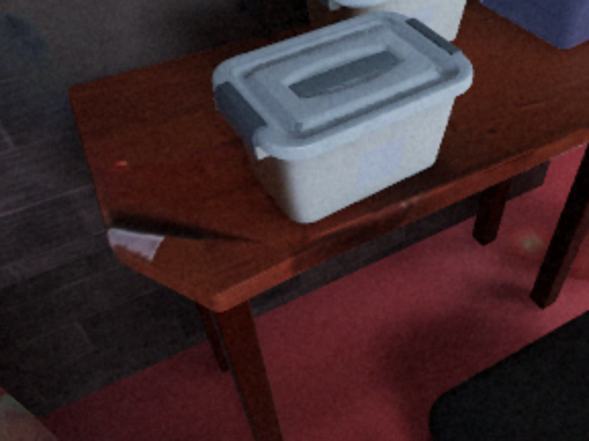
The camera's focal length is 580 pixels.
Question: In this image, which is closer: point <3, 380> or point <426, 96>? Reply in plain English.
Answer: Point <426, 96> is the nearer one.

Question: In this image, which is closer: point <555, 274> or point <387, 125>? Reply in plain English.
Answer: Point <387, 125> is the nearer one.

Question: In this image, which is closer: point <512, 425> or point <387, 78>? Reply in plain English.
Answer: Point <387, 78> is the nearer one.

Question: How far is point <338, 197> from me, looking through this camera? Reply in plain English.
Answer: Depth: 618mm.

Question: Point <3, 380> is how far from point <338, 197>? Reply in plain English.
Answer: ~901mm

